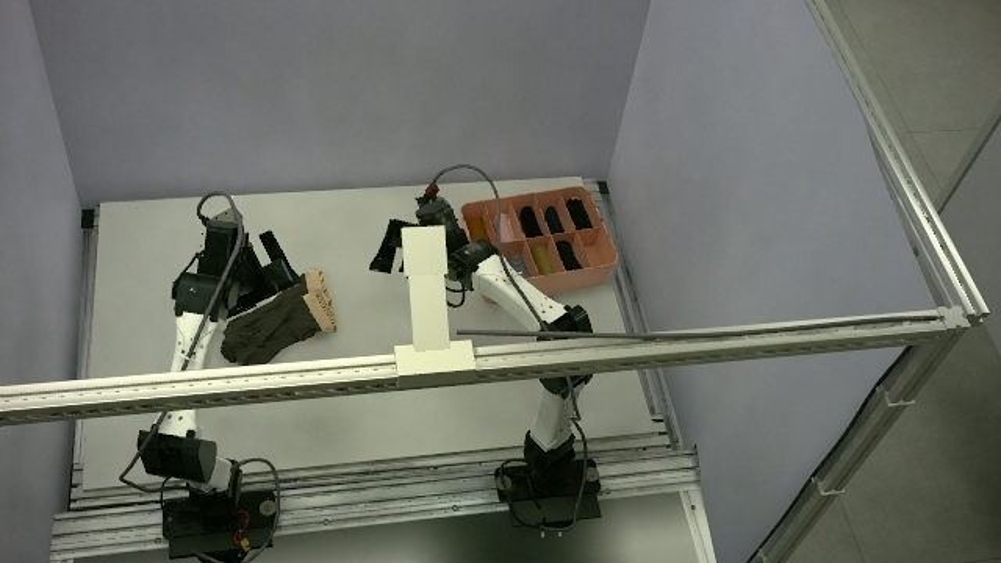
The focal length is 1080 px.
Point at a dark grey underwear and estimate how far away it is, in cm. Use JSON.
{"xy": [302, 305], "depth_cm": 224.5}
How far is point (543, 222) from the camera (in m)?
2.418
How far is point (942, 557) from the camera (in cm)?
292.7
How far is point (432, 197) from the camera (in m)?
1.997
